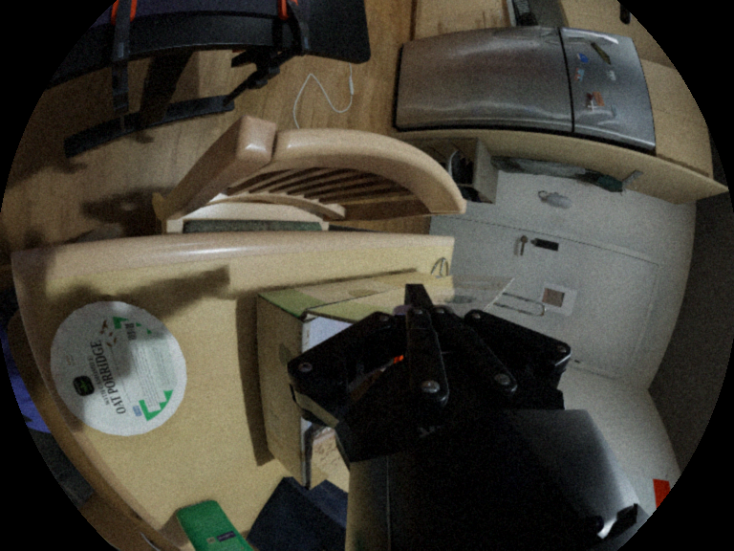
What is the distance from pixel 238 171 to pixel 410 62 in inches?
73.96

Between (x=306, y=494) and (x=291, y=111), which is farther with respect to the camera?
(x=291, y=111)

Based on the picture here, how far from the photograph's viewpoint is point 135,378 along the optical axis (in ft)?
0.478

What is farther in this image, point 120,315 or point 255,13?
point 255,13

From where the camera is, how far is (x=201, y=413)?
23.7cm

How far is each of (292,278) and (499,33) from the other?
1846mm

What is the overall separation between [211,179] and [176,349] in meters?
0.151

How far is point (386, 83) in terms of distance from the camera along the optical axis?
1418 mm

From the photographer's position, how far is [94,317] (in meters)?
0.113

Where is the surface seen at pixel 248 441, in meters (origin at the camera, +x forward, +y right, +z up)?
(0.301, -0.177, -0.249)

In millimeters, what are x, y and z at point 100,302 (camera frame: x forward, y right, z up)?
(117, -200, -20)

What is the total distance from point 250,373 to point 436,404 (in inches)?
11.58

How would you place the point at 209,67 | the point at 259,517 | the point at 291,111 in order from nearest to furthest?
the point at 259,517, the point at 209,67, the point at 291,111

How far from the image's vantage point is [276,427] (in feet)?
0.961

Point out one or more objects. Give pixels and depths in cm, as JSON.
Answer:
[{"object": "wooden chair", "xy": [341, 174], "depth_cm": 35.0}]

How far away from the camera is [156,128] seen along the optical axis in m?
0.580

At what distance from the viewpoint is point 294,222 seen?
63.0 cm

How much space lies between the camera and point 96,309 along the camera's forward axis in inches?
4.47
